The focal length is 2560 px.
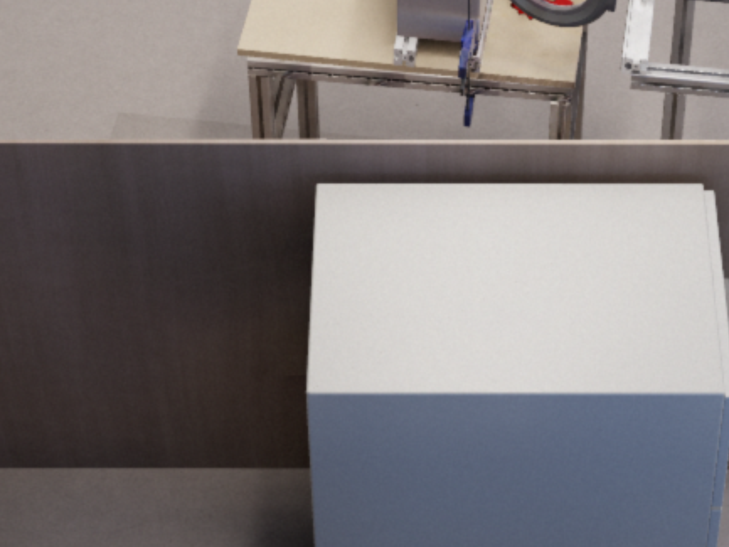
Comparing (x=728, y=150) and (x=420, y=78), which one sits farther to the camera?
(x=420, y=78)

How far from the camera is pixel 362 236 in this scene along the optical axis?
4.079m

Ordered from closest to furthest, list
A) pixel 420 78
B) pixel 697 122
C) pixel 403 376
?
pixel 403 376 < pixel 420 78 < pixel 697 122

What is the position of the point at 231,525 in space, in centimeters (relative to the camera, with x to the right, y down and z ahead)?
(-24.8, 47.1, 480.2)

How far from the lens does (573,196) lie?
413.2 cm

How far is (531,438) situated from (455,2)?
0.929 metres

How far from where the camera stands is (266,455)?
4.858 meters

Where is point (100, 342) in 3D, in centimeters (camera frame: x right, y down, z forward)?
(-47.0, 12.2, 457.6)

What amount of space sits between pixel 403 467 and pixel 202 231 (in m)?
0.599

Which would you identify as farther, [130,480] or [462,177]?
[130,480]

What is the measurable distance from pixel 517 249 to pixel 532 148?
0.599ft

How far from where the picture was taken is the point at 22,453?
486.7cm

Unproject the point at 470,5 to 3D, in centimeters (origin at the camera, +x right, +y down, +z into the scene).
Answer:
(18.6, -47.1, 449.2)

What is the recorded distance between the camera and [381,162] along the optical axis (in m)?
4.161

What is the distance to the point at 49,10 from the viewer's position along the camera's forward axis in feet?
19.088

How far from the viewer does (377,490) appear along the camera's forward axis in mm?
4025

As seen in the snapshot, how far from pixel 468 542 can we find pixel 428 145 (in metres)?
0.641

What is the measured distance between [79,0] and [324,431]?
2184mm

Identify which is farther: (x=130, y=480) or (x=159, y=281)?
(x=130, y=480)

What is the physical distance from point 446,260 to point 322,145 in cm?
28.6

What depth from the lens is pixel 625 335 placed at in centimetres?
392.3

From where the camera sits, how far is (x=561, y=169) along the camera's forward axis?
416.6cm

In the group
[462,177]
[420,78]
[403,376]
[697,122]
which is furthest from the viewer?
[697,122]
